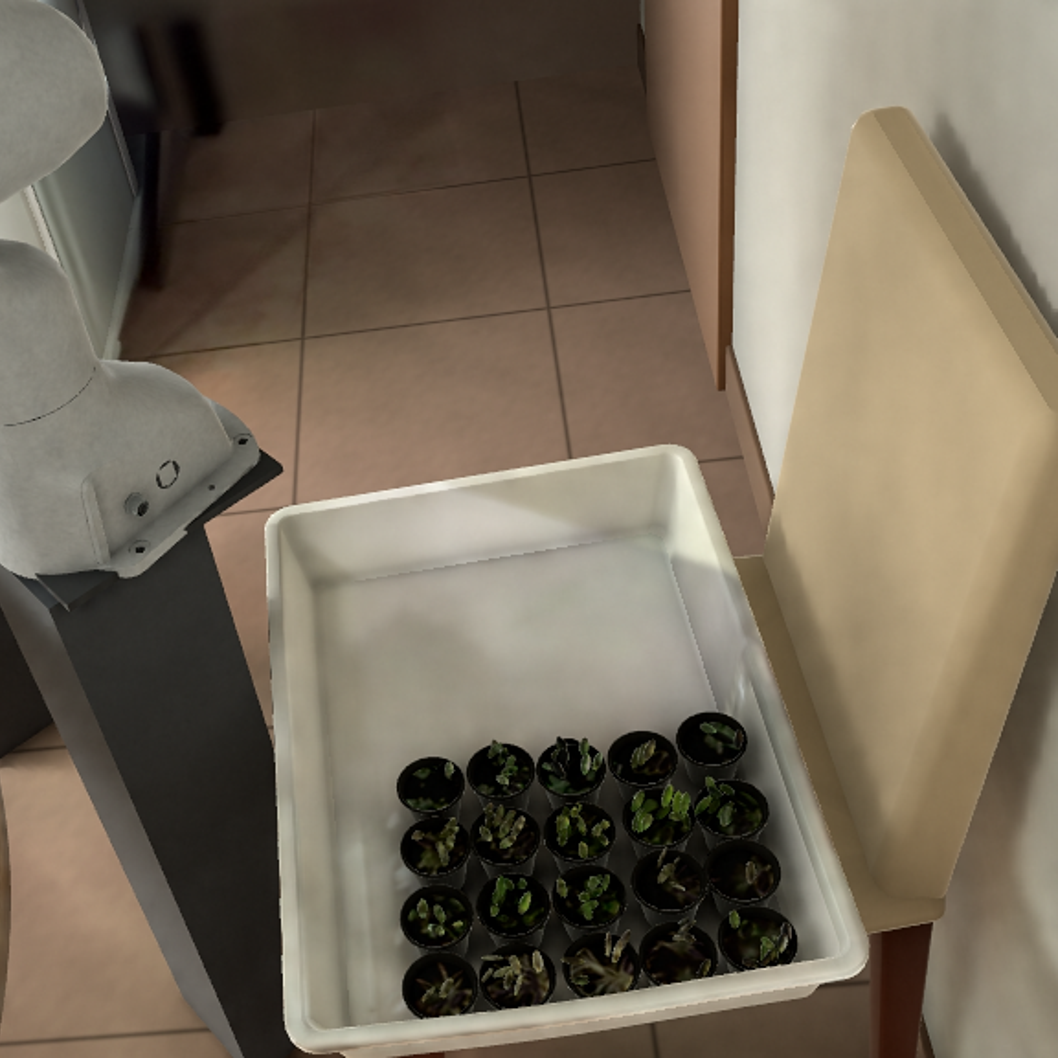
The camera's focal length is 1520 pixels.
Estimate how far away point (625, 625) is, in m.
1.396
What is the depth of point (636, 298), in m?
2.548
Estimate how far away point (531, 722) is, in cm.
133.3
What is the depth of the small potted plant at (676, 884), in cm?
114.5
